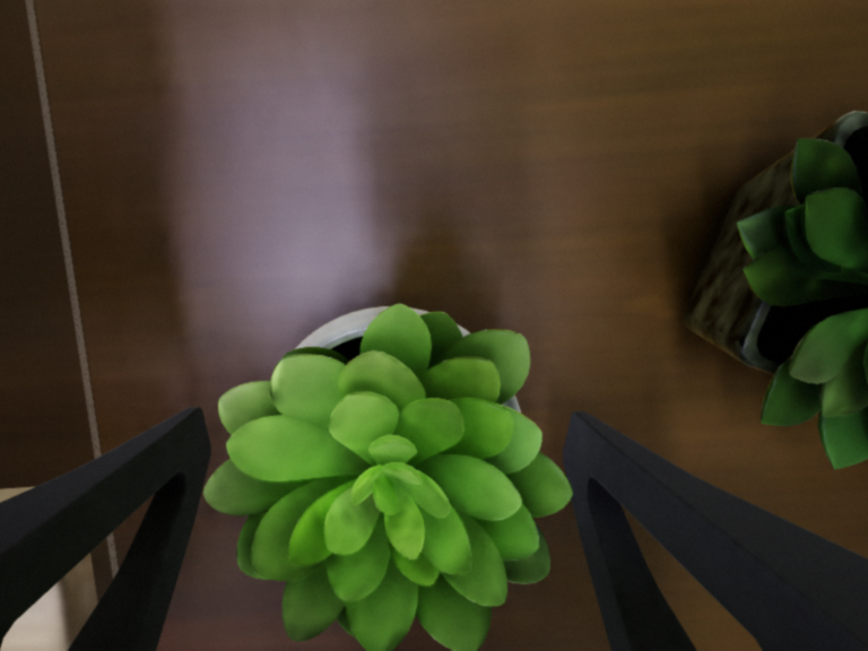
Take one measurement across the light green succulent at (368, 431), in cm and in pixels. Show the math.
Actual size ≈ 6.5 cm
Endpoints: (334, 318), (432, 637)
Size in the image = sqrt((432 - 334)^2 + (637 - 318)^2) = 334 px
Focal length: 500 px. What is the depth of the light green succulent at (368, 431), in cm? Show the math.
Depth = focal length * actual size / size in the image = 500 * 6.5 / 334 = 9.7 cm
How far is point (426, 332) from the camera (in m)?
0.10
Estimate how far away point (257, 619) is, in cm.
15.6
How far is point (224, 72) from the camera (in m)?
0.14
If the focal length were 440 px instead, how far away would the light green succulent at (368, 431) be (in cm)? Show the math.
Depth = focal length * actual size / size in the image = 440 * 6.5 / 334 = 8.6 cm
